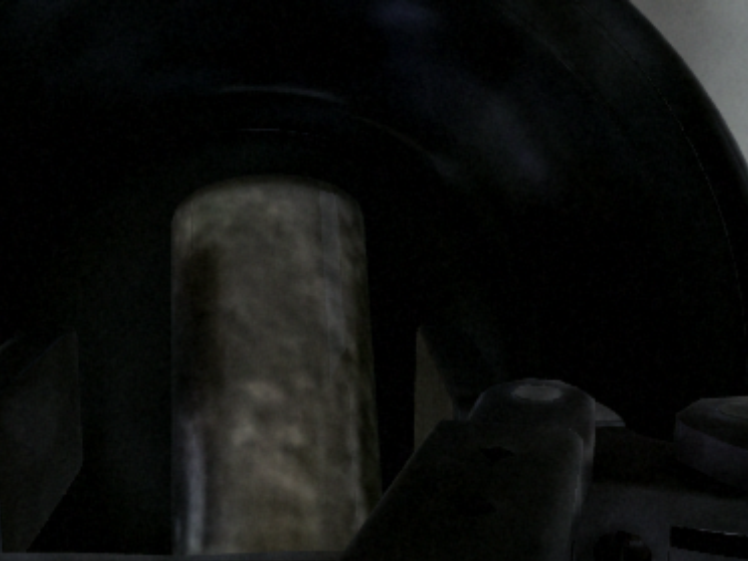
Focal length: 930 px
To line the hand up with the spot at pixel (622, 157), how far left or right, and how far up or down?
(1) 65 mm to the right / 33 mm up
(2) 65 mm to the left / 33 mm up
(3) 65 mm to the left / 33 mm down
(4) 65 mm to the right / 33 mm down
(1) 65 mm to the right / 33 mm up
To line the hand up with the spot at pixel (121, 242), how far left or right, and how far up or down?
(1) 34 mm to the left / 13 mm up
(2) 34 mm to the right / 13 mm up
(1) 34 mm to the left / 13 mm up
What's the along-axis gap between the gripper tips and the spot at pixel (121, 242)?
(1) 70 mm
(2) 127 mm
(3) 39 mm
(1) 70 mm
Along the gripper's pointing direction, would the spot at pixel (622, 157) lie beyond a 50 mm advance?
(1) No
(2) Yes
(1) No
